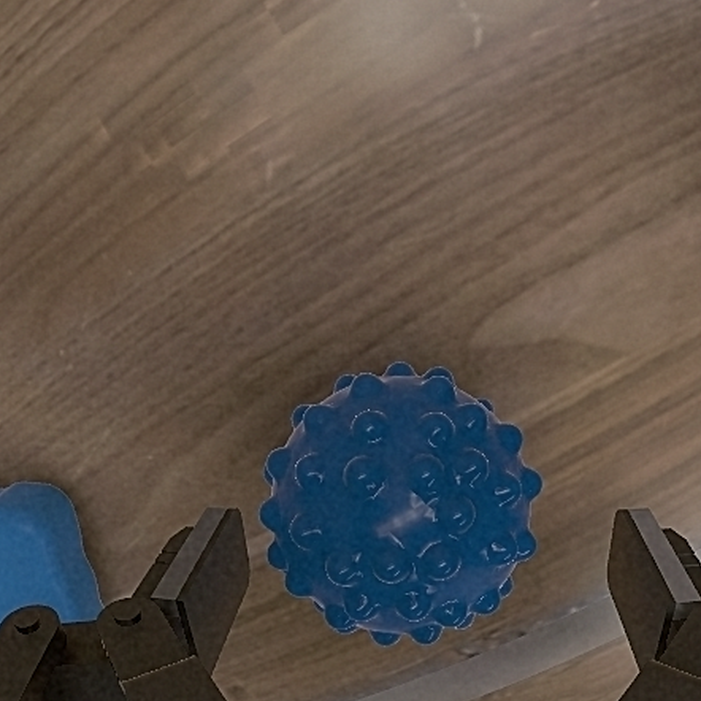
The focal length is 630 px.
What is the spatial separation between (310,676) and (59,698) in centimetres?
12.0

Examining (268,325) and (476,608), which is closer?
(476,608)

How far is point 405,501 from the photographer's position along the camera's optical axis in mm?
108

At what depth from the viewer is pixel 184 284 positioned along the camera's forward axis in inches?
6.21

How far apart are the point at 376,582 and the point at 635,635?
0.177 feet

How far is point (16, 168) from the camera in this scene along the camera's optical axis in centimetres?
15.4

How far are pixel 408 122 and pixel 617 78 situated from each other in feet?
0.169

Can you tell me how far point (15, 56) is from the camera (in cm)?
14.4

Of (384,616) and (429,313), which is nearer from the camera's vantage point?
(384,616)

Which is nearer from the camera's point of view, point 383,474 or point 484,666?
point 383,474

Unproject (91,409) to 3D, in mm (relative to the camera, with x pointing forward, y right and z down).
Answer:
(172, -76, 17)

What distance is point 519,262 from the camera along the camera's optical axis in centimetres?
14.6

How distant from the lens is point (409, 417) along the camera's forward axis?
11.7cm

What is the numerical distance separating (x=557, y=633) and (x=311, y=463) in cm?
11.9

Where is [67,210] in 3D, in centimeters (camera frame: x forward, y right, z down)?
(15.5, -7.7, -3.7)

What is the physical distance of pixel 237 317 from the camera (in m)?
0.159

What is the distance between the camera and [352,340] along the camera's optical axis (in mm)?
157

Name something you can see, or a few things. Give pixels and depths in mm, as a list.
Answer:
- blue spiky ball (351, 482): 109 mm
